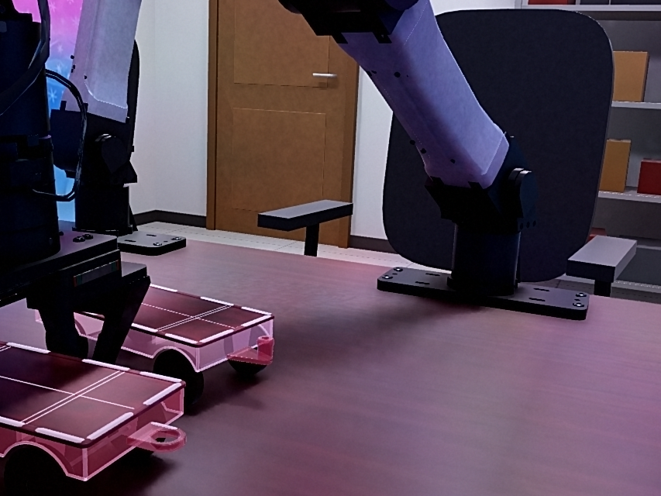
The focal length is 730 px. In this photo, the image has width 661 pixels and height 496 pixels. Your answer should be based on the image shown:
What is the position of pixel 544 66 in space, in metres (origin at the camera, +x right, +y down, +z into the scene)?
(0.433, -0.368, 1.465)

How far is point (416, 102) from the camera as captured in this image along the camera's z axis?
553 millimetres

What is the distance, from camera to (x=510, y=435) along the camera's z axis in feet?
1.38

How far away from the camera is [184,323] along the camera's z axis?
0.45 metres

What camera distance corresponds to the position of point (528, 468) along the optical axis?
38.4cm

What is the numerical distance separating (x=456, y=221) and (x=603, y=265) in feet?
1.56

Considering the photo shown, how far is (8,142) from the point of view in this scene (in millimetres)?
311

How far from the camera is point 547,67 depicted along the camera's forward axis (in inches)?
57.56

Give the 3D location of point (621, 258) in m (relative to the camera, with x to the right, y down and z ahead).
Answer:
(0.461, 0.017, 1.142)

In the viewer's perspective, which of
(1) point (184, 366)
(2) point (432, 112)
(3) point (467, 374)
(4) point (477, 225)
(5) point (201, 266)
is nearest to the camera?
(1) point (184, 366)

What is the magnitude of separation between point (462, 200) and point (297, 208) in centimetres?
83.5

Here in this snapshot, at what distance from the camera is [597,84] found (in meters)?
1.42

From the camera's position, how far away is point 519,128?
149.0cm

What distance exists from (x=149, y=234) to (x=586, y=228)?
90.9 centimetres

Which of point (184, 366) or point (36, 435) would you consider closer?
point (36, 435)

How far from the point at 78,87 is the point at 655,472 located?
2.275ft

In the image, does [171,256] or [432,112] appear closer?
[432,112]

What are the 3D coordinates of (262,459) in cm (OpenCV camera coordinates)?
(-3.6, 11.1, 38.1)

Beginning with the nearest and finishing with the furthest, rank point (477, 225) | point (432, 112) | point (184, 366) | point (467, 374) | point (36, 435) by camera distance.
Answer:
point (36, 435)
point (184, 366)
point (467, 374)
point (432, 112)
point (477, 225)

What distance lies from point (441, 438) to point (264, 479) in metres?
0.11

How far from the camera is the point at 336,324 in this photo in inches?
23.93

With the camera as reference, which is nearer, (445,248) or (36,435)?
(36,435)

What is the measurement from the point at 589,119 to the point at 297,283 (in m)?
0.93
